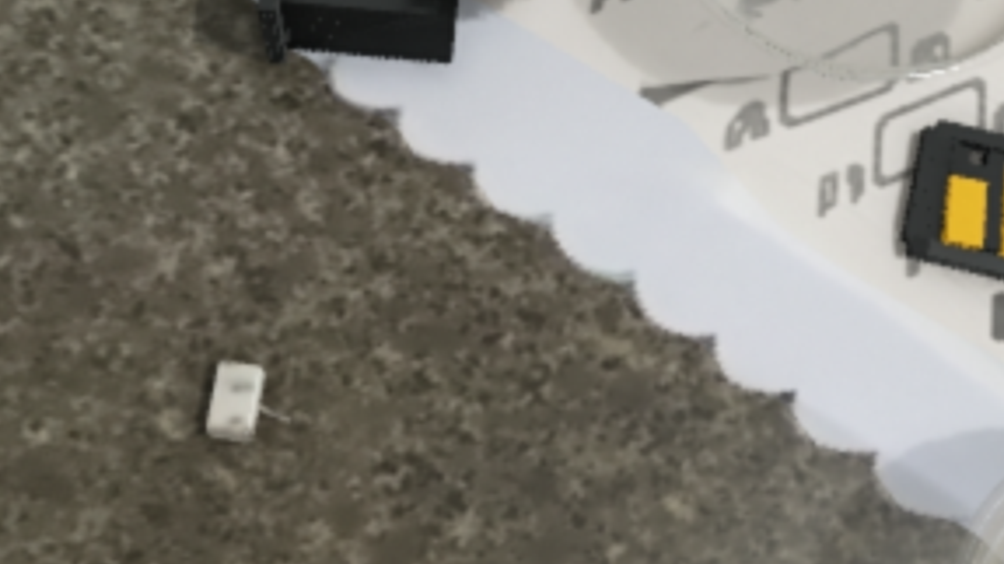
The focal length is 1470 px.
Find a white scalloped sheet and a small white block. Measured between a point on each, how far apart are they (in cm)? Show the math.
White scalloped sheet: at (697, 239), depth ≈ 54.5 cm
Small white block: at (225, 404), depth ≈ 51.8 cm
Offset across the image ≈ 18.1 cm
Depth offset = 54.5 - 51.8 = 2.7 cm
Distance = √(offset across the image² + depth offset²) = √(18.1² + 2.7²) = 18.3 cm
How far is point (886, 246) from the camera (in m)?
0.54
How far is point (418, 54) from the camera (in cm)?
56.4
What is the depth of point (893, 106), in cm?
56.0
